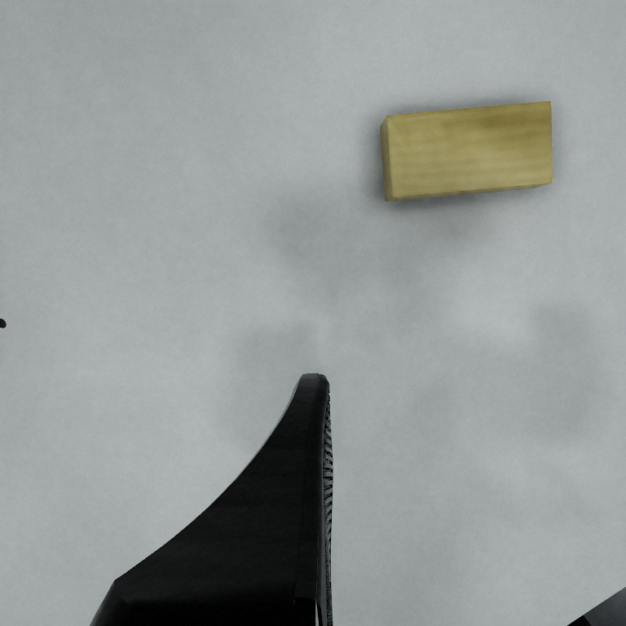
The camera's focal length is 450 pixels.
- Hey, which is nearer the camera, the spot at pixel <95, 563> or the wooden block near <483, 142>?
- The wooden block near <483, 142> is nearer the lens.
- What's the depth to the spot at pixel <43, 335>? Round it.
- That's 0.18 m.
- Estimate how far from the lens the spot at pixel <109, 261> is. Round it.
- Its depth is about 0.17 m.
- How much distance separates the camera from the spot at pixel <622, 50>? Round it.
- 0.17 m.
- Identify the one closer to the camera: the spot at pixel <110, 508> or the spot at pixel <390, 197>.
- Looks like the spot at pixel <390, 197>.
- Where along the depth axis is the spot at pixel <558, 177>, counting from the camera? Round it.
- Maybe 0.17 m.
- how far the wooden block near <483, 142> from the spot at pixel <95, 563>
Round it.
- Estimated: 0.23 m.
